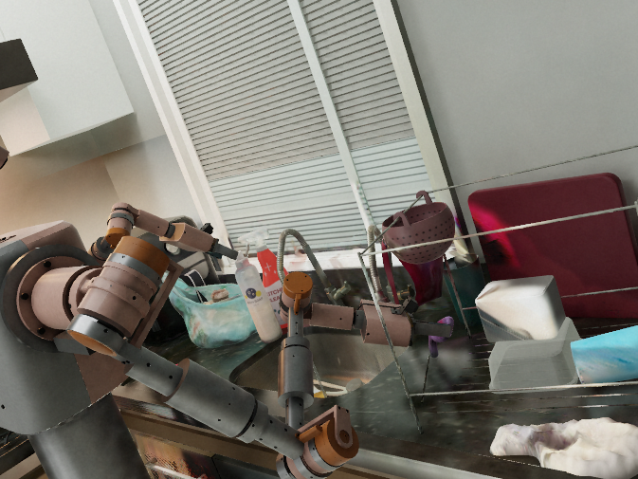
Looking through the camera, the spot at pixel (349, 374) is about 1.81 m away.
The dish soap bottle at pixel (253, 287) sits 1.82 m from the camera.
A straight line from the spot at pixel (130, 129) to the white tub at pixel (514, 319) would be 1.58 m long.
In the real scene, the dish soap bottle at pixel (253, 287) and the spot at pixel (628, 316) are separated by 0.92 m, point to point.
